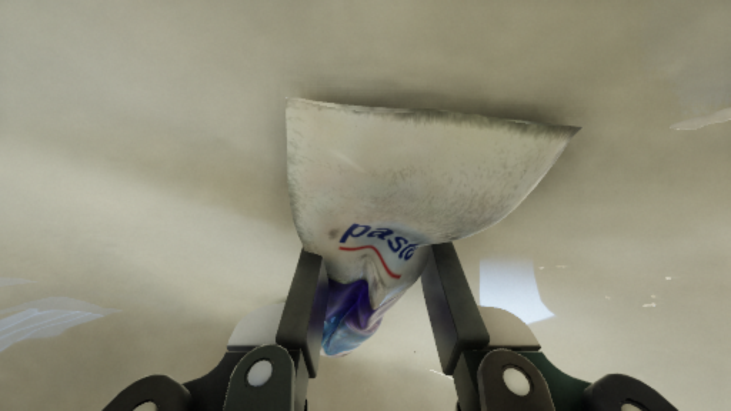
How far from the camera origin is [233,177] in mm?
70

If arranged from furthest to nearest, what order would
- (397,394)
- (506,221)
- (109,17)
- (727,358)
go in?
(397,394), (727,358), (506,221), (109,17)

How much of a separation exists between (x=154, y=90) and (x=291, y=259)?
94mm

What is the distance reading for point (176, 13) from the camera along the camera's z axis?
0.031 m

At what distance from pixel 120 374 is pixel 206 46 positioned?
0.574 feet

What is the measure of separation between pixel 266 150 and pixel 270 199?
0.083 ft

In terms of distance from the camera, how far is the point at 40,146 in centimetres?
5.0

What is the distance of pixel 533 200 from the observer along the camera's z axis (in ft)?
0.239

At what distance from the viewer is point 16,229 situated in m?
0.078

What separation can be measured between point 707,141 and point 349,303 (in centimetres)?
11.2

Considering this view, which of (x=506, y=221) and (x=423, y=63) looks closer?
(x=423, y=63)

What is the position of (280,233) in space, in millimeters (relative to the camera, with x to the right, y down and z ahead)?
(-36, 12, 103)

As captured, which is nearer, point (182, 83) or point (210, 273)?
point (182, 83)

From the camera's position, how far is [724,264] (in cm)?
7.9

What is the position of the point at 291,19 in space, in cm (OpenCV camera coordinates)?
(-1.0, -2.5, 3.3)

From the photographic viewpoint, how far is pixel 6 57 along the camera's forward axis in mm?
34

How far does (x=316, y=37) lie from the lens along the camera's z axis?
3.5cm

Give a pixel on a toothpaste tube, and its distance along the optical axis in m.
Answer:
[367,181], 0.047 m
